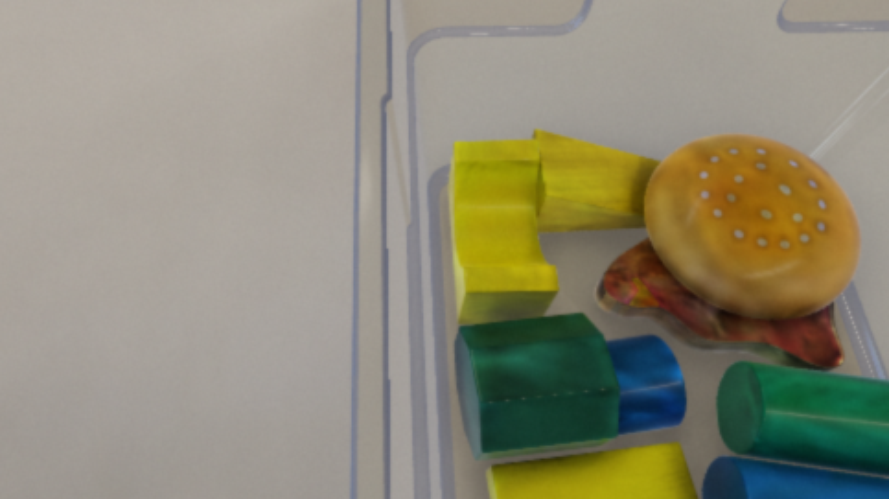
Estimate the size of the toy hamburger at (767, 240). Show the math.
True size ≈ 7.1 cm
Edge pixels: (676, 149), (830, 303)
Size in the image = √((830 - 676)² + (303 - 149)²) = 218 px
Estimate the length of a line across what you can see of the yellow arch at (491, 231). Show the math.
True size ≈ 3.1 cm
Edge pixels: (451, 234), (537, 228)
Size in the image = √((537 - 451)² + (234 - 228)²) = 86 px
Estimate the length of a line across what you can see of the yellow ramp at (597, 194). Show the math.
True size ≈ 3.3 cm
Edge pixels: (596, 143), (599, 230)
Size in the image = √((599 - 596)² + (230 - 143)²) = 87 px
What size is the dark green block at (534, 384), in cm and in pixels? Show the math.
True size ≈ 4.9 cm
Edge pixels: (458, 394), (616, 375)
Size in the image = √((616 - 458)² + (394 - 375)²) = 159 px
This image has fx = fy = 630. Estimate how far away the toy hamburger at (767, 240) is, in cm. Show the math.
Depth = focal length · true size / size in the image = 630 · 7.1 / 218 = 20.5 cm
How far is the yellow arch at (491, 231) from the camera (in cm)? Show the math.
Depth = focal length · true size / size in the image = 630 · 3.1 / 86 = 22.7 cm
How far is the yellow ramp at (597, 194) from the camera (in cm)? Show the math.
Depth = focal length · true size / size in the image = 630 · 3.3 / 87 = 23.9 cm
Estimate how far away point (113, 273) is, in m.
0.24
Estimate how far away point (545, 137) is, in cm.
22.8
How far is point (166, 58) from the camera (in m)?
0.29
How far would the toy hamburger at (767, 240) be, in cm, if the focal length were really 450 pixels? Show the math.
Depth = focal length · true size / size in the image = 450 · 7.1 / 218 = 14.7 cm
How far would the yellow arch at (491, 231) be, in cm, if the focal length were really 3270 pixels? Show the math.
Depth = focal length · true size / size in the image = 3270 · 3.1 / 86 = 117.9 cm
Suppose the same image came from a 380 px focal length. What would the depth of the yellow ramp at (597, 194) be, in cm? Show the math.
Depth = focal length · true size / size in the image = 380 · 3.3 / 87 = 14.4 cm
